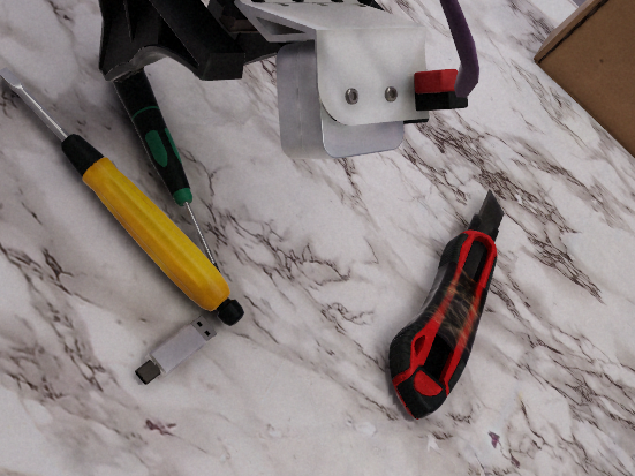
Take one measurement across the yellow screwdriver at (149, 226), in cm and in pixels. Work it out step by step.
Real span ≈ 17.0 cm
Edge pixels: (3, 69), (237, 321)
Apparent span = √((237 - 3)² + (321 - 69)²) = 344 px
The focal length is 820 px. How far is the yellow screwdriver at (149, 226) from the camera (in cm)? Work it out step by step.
Distance = focal length × real span / apparent span = 820 × 17.0 / 344 = 40.5 cm
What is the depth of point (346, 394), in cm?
42.5
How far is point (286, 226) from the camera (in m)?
0.462
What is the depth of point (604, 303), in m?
0.575
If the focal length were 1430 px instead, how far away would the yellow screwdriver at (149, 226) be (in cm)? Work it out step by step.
Distance = focal length × real span / apparent span = 1430 × 17.0 / 344 = 70.7 cm
